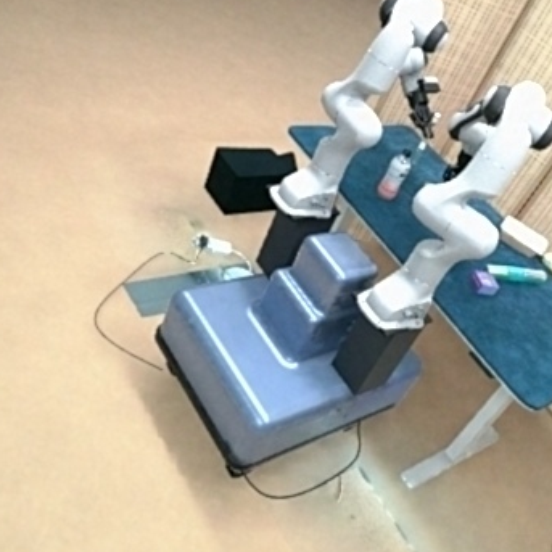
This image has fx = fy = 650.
farther one between the point at (296, 137) and the point at (327, 187)	The point at (296, 137).
farther one between the point at (353, 119) and the point at (515, 47)	The point at (515, 47).
farther one between the point at (448, 79) and the point at (506, 329)	The point at (448, 79).
the point at (198, 309) distance to camera	7.0 ft.
estimated 3D distance, the point at (448, 79) to the point at (327, 187)	3.5 ft.
